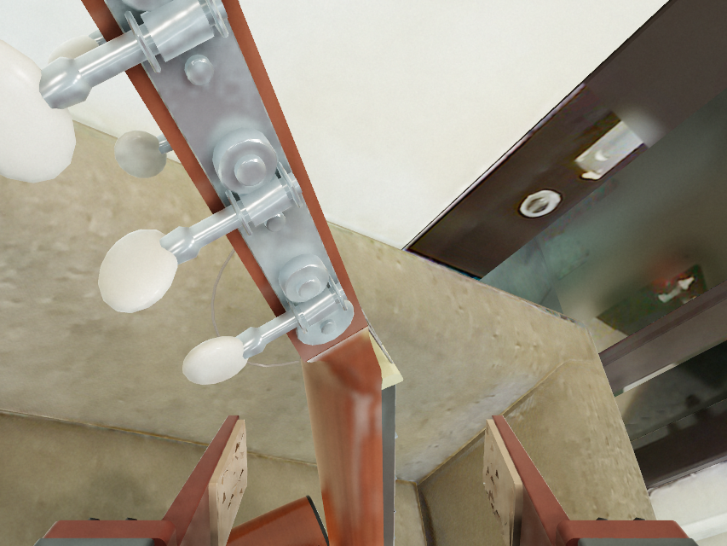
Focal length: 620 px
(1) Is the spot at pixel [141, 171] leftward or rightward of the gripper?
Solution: Left
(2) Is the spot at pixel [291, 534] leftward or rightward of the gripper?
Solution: Left
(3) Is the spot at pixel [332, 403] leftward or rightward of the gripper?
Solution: Left
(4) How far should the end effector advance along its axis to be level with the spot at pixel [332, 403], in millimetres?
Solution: Roughly 19 millimetres
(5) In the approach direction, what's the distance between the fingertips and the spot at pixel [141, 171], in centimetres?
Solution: Roughly 0.8 centimetres
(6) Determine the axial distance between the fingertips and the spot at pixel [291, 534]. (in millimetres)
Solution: Roughly 321 millimetres
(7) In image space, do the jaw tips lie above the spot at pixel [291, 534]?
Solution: Yes
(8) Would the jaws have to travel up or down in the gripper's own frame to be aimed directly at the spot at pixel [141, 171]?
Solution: Up
